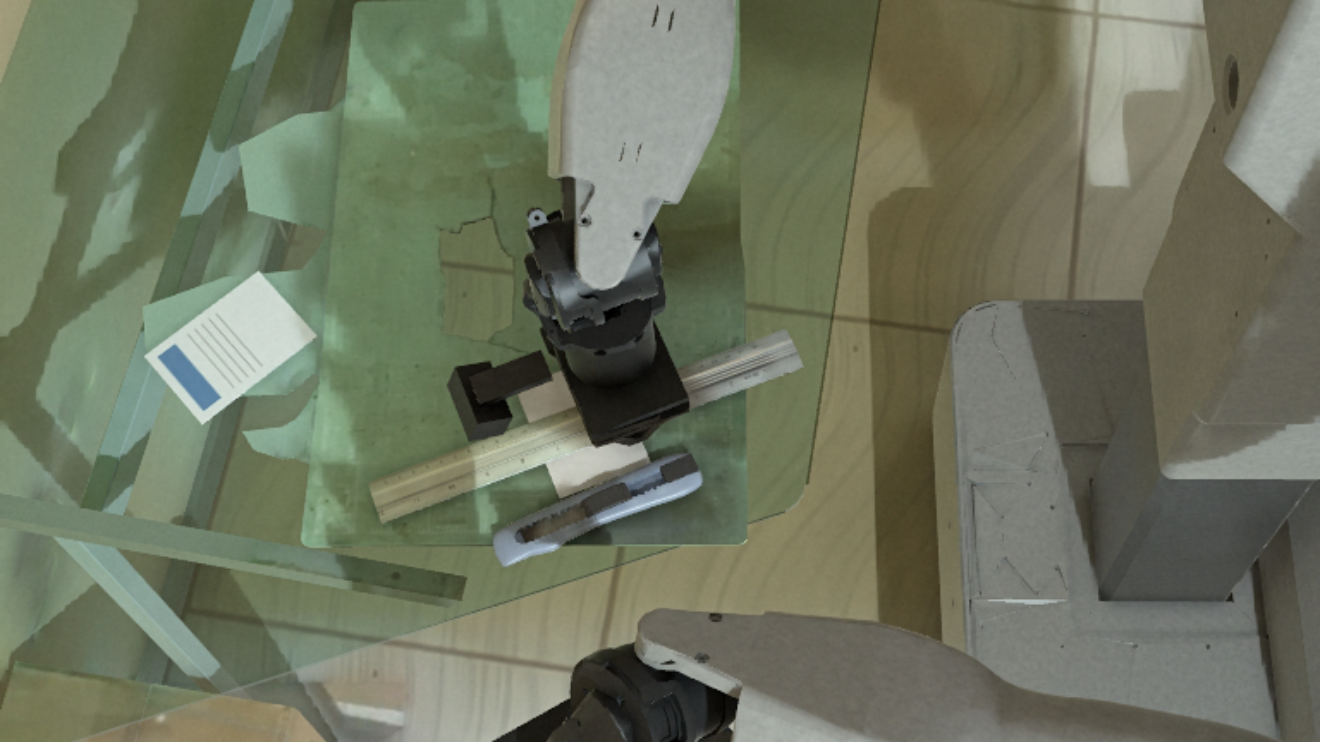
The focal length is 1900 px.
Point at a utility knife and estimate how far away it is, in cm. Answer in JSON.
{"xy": [540, 526], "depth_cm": 126.0}
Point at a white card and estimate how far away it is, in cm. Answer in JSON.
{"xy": [586, 474], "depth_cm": 127.8}
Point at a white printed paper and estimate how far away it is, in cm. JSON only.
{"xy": [229, 330], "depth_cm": 133.8}
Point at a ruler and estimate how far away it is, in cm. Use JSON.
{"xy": [513, 456], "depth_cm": 128.3}
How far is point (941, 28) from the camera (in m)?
2.303
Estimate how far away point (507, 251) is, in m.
1.355
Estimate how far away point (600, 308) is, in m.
1.067
